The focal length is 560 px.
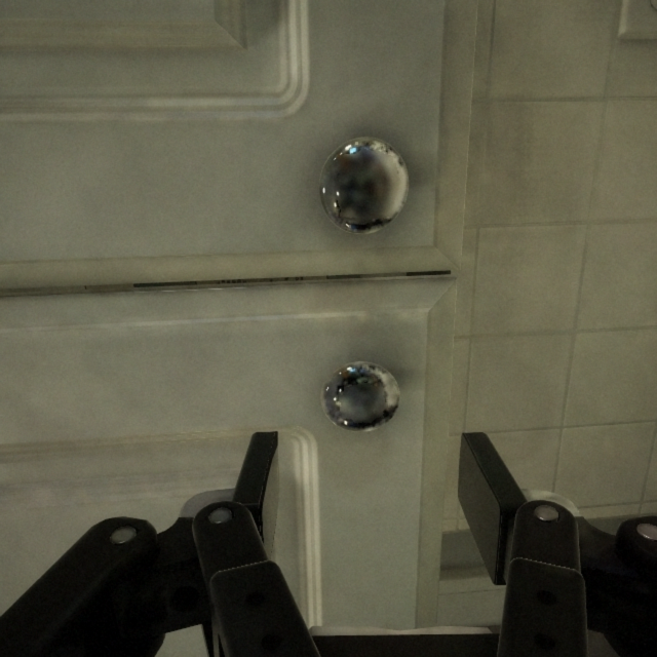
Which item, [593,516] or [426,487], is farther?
[593,516]

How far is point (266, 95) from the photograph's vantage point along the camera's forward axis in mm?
193

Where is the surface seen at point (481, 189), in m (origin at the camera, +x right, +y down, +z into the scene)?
(0.141, -0.128, 0.516)

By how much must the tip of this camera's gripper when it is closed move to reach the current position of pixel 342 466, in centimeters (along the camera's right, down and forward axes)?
(-0.5, 2.2, 7.6)

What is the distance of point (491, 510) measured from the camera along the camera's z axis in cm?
13.1

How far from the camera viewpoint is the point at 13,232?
0.640 feet

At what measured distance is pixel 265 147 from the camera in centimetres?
19.5

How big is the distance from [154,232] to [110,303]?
0.109 feet

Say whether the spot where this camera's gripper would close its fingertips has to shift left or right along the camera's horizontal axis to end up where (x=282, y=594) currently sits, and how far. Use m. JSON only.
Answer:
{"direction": "left", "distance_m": 0.019}

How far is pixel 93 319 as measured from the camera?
0.209m

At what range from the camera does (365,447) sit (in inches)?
9.43

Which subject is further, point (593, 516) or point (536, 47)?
point (593, 516)

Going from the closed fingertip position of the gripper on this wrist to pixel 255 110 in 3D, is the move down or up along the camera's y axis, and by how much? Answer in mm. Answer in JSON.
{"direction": "up", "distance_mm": 112}

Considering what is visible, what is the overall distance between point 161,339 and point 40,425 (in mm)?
60

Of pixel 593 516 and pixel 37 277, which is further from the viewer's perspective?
pixel 593 516

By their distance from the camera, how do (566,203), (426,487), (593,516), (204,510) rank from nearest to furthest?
(204,510) → (426,487) → (566,203) → (593,516)

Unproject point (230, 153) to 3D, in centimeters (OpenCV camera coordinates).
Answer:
(-3.4, -6.1, 19.4)

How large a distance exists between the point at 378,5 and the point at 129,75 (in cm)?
8.5

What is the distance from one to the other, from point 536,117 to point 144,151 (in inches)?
16.37

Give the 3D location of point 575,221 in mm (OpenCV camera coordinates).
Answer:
(236, -103, 536)

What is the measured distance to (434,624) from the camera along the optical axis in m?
0.284

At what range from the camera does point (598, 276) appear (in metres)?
0.557

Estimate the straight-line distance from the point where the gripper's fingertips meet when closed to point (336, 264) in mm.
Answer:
80

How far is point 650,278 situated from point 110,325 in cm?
54.1

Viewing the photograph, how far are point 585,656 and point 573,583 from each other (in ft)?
0.046

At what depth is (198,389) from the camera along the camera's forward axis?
0.727 feet

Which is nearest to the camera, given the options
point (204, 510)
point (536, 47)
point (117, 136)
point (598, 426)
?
point (204, 510)
